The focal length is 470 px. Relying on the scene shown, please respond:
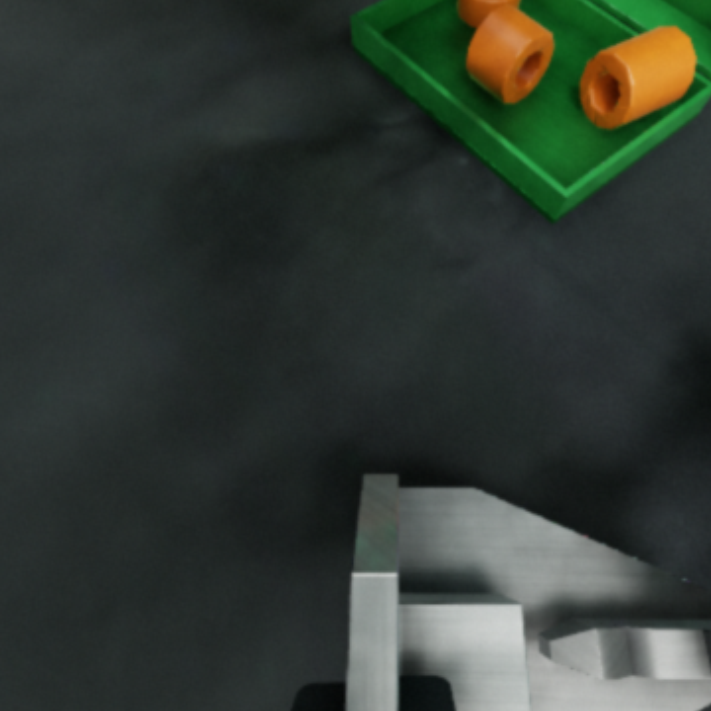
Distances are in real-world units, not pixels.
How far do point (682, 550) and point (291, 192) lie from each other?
194 mm

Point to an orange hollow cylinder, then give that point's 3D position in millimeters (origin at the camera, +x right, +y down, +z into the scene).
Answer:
[634, 93], at (111, -103, 175)

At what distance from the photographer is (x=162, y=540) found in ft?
0.505

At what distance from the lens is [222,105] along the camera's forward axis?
0.225 meters

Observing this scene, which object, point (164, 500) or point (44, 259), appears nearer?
point (164, 500)

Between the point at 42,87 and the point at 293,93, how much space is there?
11.9 centimetres

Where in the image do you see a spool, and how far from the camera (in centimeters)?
(496,48), 18.7 centimeters

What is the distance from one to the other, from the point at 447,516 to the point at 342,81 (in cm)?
20.8

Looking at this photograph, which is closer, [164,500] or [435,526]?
[435,526]

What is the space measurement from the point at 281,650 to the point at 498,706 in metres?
0.081

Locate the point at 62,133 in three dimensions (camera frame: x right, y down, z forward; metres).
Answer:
(-0.130, -0.100, 0.224)

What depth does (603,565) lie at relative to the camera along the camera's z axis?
0.101 meters

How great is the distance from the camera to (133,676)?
0.141 metres

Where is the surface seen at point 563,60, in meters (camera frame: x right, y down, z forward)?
(0.101, -0.142, 0.216)

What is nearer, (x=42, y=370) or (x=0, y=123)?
(x=42, y=370)

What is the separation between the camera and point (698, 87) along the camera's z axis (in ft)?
0.628

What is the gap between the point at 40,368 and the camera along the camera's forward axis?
0.590ft

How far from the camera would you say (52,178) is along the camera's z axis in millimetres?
214

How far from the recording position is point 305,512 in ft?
0.503
